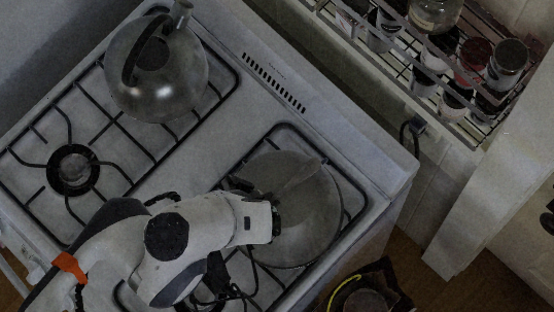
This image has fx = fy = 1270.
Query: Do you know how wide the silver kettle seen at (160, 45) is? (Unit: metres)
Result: 0.18
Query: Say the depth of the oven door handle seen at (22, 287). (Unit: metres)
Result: 2.46
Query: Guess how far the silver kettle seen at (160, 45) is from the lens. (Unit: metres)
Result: 2.38
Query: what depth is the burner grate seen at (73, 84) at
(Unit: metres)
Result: 2.39
